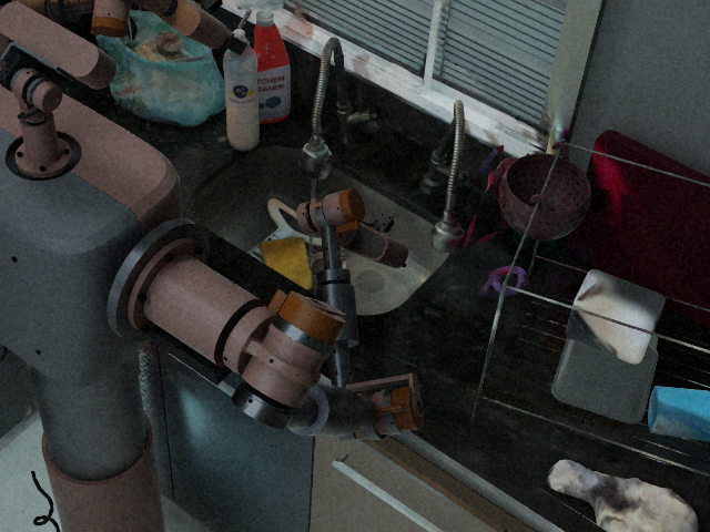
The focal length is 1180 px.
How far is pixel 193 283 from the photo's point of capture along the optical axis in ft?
4.561

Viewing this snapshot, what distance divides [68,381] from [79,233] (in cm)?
28.9

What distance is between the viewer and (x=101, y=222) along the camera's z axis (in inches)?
53.99

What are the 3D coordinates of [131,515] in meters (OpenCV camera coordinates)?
(-0.370, 0.414, 1.948)

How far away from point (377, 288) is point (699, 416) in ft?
2.256

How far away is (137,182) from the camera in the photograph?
141.9cm

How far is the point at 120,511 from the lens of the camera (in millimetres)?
1921

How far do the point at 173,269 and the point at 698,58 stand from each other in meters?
0.892

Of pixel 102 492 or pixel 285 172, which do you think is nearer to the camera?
pixel 102 492

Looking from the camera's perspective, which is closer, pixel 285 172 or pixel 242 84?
pixel 242 84

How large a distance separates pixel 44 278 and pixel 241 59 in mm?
828

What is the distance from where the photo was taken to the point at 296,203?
2376 mm

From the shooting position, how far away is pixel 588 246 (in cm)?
208.7

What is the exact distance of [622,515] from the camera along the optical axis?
68.66 inches

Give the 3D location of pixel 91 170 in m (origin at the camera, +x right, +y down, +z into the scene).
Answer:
(-0.320, -0.117, 1.429)

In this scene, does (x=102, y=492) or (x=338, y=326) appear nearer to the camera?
(x=338, y=326)

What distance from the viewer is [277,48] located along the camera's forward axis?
2.196 meters
